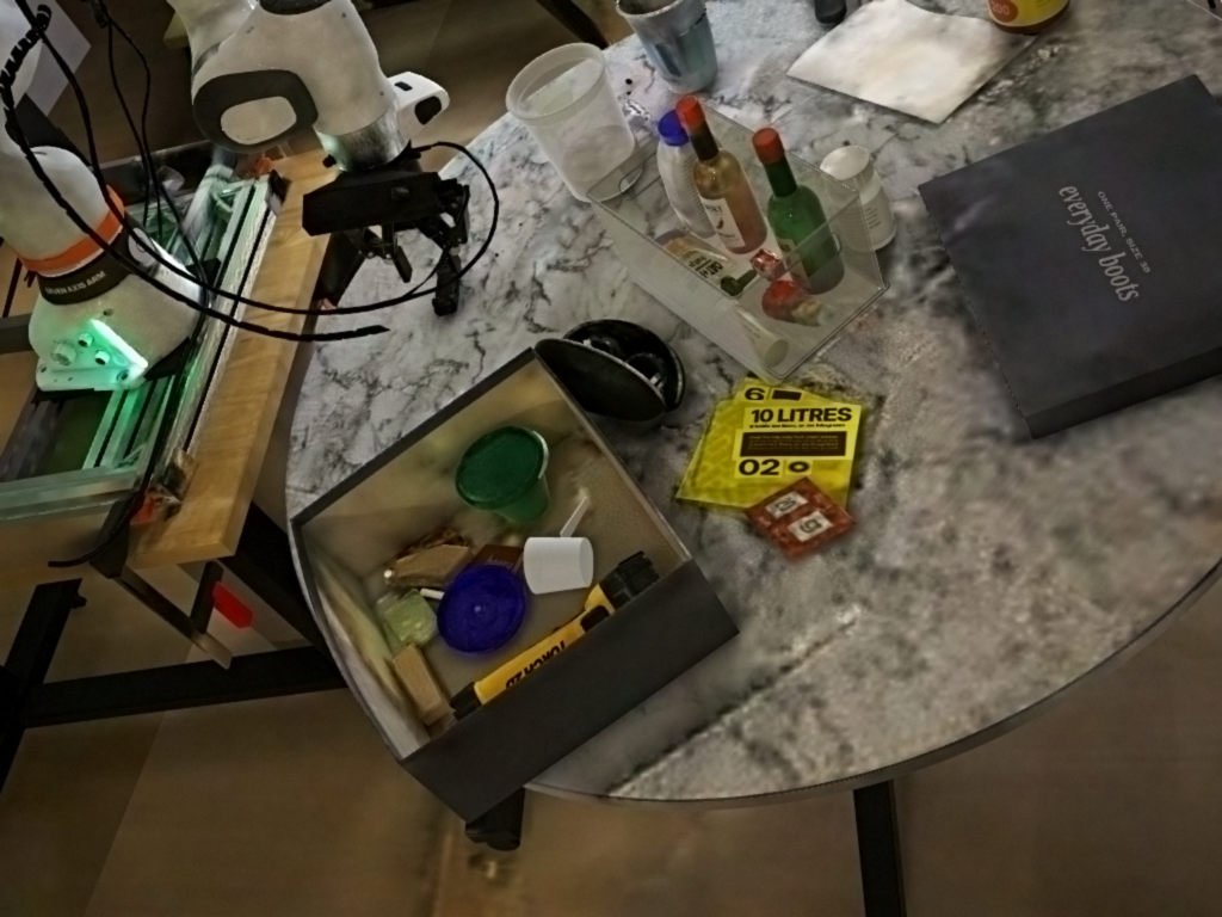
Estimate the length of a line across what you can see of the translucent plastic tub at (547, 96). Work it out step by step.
True size: about 10.1 cm
Edge pixels: (539, 147), (614, 90)
Size in pixels = sqrt((614 - 539)^2 + (147 - 90)^2) = 94 px
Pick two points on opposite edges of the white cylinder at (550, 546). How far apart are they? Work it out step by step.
True size: about 5.8 cm
Edge pixels: (523, 549), (589, 542)
Size in pixels = sqrt((589 - 523)^2 + (549 - 542)^2) = 66 px
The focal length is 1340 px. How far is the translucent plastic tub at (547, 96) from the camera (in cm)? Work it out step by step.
Distance = focal length * true size / size in pixels = 1340 * 10.1 / 94 = 144.0 cm
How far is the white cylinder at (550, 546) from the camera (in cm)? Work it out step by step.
Distance = focal length * true size / size in pixels = 1340 * 5.8 / 66 = 117.8 cm
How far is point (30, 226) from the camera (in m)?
1.338
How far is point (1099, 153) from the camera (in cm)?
120.6
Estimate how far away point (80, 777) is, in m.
2.299
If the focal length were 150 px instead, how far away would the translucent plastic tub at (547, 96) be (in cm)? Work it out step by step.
Distance = focal length * true size / size in pixels = 150 * 10.1 / 94 = 16.1 cm
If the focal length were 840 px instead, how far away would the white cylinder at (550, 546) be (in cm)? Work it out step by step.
Distance = focal length * true size / size in pixels = 840 * 5.8 / 66 = 73.8 cm
